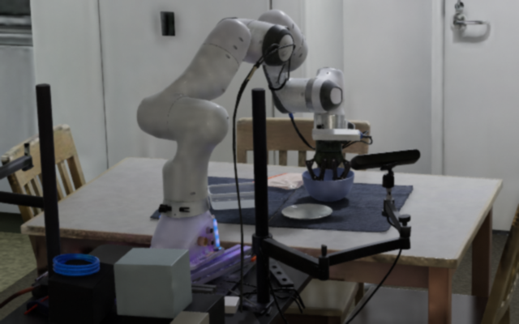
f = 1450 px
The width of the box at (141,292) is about 0.17 m.
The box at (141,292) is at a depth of 3.05 m.
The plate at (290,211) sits 4.01 m from the camera.
